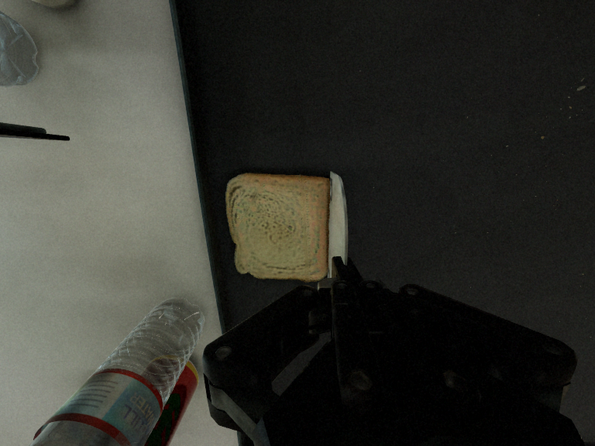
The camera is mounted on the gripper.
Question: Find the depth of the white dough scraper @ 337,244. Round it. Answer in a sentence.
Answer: The camera sees the white dough scraper @ 337,244 at a depth of 7 in.

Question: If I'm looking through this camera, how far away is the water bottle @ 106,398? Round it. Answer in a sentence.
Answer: The water bottle @ 106,398 lies at roughly 6 in from the camera.

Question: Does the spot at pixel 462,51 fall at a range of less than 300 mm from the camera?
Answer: Yes

